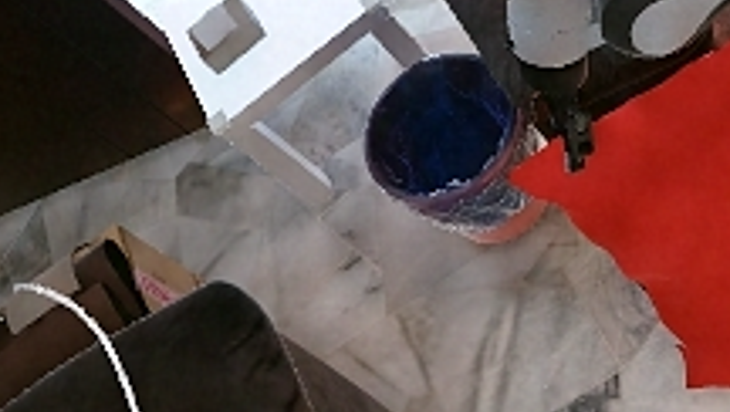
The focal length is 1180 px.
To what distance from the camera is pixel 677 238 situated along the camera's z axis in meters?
1.43

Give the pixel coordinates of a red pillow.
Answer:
[701,211]

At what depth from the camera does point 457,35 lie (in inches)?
87.89

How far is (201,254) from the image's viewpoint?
7.582 ft

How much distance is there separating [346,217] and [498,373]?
438mm

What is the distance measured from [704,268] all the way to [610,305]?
0.39 meters

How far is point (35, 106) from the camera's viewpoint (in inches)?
90.30

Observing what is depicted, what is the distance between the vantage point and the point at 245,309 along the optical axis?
1509mm

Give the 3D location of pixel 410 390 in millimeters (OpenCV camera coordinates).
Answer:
(77, 301, 1983)

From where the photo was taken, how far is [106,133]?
2.40 m

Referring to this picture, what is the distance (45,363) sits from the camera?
5.422 feet

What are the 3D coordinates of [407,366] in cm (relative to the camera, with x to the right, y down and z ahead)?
(7.2, 26.5, 200.3)

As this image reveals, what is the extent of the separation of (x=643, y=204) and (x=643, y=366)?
0.49m

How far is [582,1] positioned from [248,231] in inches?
47.55

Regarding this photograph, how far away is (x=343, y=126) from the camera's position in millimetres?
2274

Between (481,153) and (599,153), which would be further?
(481,153)

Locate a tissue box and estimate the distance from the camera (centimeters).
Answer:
(217, 55), 195.9 centimeters
